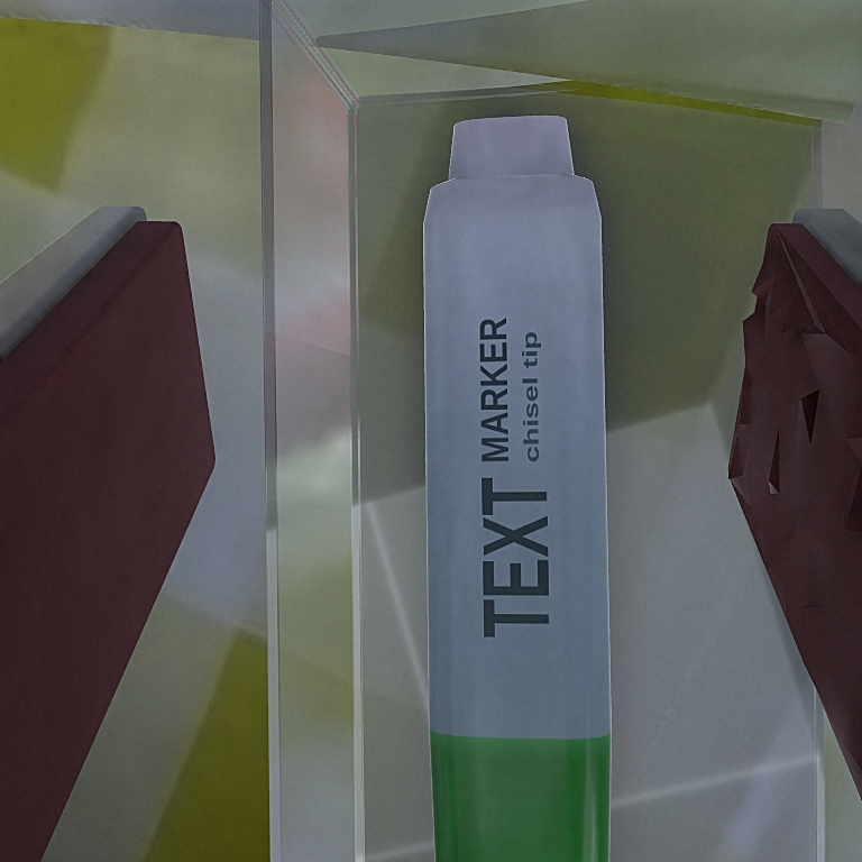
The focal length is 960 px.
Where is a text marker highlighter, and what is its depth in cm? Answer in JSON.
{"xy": [539, 733], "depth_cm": 13.2}
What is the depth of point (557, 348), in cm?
13.1
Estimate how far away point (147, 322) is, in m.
0.063
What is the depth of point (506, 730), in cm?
13.2
